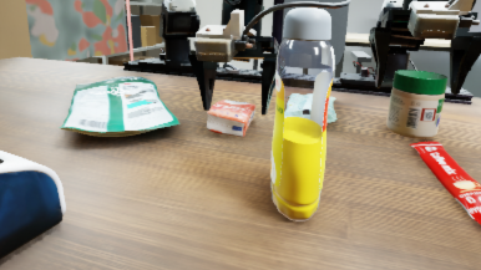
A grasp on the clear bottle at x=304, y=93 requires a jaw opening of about 4 centimetres.
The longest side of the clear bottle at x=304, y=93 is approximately 14 centimetres.
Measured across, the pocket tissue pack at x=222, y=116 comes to 6 centimetres.
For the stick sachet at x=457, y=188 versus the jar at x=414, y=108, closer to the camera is the stick sachet.
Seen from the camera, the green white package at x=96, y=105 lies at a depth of 47 centimetres.
